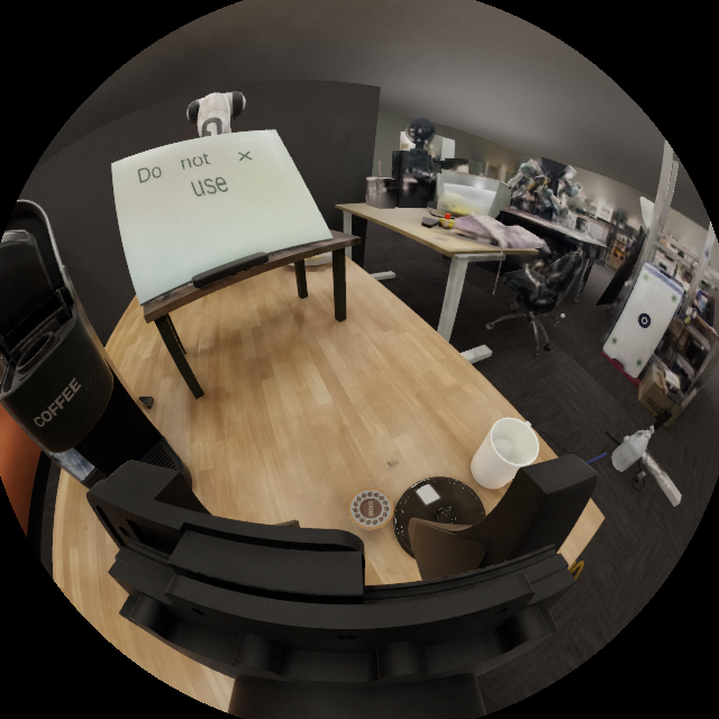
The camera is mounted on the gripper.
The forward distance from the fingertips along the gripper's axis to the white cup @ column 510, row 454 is seven inches.
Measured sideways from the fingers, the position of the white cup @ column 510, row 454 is nine inches to the right.
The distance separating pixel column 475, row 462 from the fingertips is ten inches.
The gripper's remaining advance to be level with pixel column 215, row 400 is eleven inches.
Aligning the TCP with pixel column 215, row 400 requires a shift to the left.
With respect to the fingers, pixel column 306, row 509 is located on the left.
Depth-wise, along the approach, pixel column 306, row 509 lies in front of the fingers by five inches.
